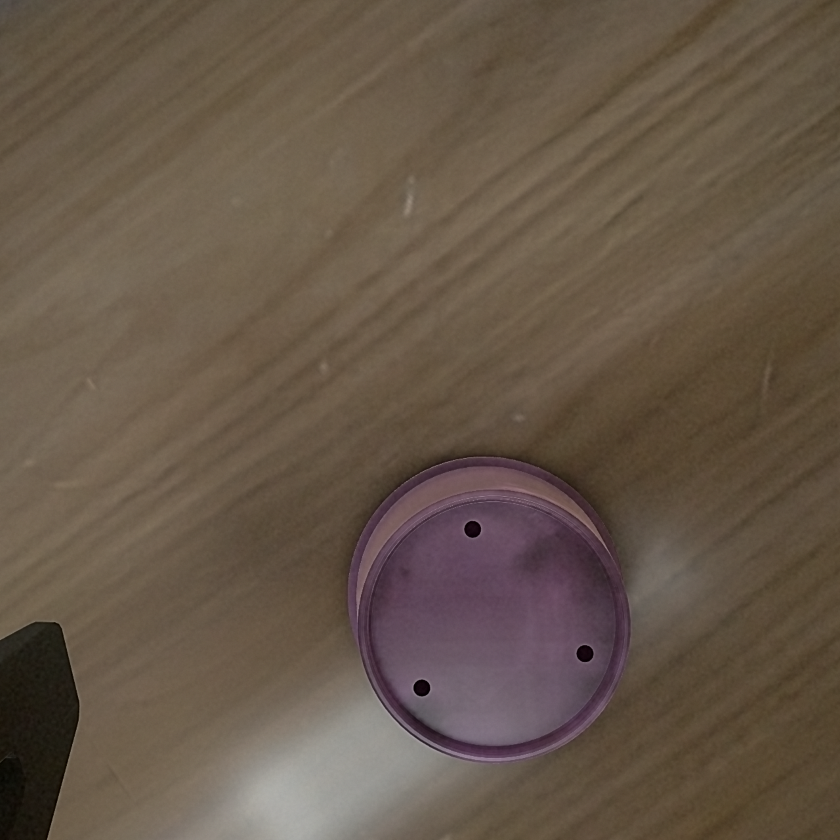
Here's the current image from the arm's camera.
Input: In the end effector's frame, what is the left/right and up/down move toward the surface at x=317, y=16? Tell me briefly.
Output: Roughly 3.4 cm left and 5.3 cm up.
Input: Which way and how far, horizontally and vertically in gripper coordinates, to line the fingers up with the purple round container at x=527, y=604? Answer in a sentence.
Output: The gripper should go 1.3 cm right and 3.7 cm down.
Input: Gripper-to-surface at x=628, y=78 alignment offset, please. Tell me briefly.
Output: Just 3.6 cm right and 4.1 cm up.
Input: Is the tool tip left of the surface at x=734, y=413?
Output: yes
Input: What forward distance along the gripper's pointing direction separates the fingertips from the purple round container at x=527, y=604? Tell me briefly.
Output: 5.9 cm in the pointing direction.
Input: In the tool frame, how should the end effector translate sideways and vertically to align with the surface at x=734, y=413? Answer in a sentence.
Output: In the end effector's frame, pointing the fingers straight at the surface at x=734, y=413 calls for a shift of 6.1 cm right and 2.4 cm down.
